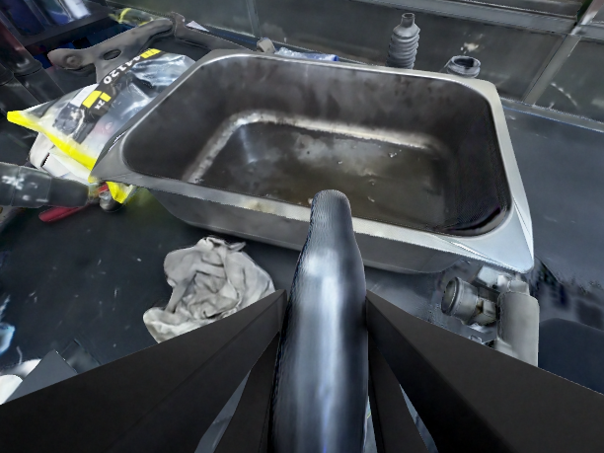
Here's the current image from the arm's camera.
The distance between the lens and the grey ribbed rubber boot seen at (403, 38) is 0.402 m.
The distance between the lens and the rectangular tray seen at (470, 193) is 0.336 m.
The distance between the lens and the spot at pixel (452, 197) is 0.390 m.
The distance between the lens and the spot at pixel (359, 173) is 0.457 m.
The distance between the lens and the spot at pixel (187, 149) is 0.453 m.
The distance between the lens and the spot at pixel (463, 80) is 0.373 m.
